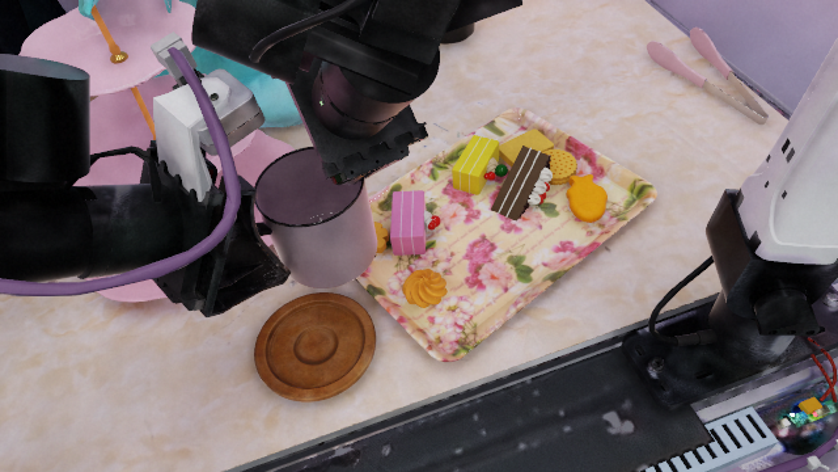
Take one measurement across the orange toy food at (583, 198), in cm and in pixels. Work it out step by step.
Actual size ≈ 4.0 cm
Opposite edges: (567, 198), (607, 198)
Apparent size = 607 - 567 = 40 px
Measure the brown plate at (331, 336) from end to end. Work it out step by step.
Actual size ≈ 11.0 cm
Opposite edges: (259, 375), (371, 319)
Apparent size = √((371 - 259)² + (375 - 319)²) = 125 px
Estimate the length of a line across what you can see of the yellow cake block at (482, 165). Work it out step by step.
Actual size ≈ 7.0 cm
Opposite edges: (466, 192), (498, 140)
Apparent size = √((498 - 466)² + (192 - 140)²) = 61 px
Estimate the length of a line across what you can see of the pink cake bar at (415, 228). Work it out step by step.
Actual size ≈ 6.9 cm
Opposite edges: (415, 190), (415, 254)
Apparent size = 254 - 190 = 64 px
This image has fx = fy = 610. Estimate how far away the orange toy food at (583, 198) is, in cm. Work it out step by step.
Depth = focal length · actual size / apparent size = 610 · 4.0 / 40 = 61.0 cm
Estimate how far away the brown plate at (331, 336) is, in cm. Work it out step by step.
Depth = focal length · actual size / apparent size = 610 · 11.0 / 125 = 53.7 cm
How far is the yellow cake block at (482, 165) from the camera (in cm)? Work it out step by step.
Depth = focal length · actual size / apparent size = 610 · 7.0 / 61 = 70.0 cm
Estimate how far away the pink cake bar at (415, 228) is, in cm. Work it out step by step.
Depth = focal length · actual size / apparent size = 610 · 6.9 / 64 = 65.8 cm
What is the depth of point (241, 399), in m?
0.54
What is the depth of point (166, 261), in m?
0.28
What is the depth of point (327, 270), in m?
0.50
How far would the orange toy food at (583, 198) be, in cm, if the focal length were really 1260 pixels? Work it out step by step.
Depth = focal length · actual size / apparent size = 1260 · 4.0 / 40 = 126.0 cm
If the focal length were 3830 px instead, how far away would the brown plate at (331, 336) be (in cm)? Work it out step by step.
Depth = focal length · actual size / apparent size = 3830 · 11.0 / 125 = 337.0 cm
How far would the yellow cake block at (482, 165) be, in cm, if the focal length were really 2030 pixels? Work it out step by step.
Depth = focal length · actual size / apparent size = 2030 · 7.0 / 61 = 233.0 cm
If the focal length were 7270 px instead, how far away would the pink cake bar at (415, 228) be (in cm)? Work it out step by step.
Depth = focal length · actual size / apparent size = 7270 · 6.9 / 64 = 783.8 cm
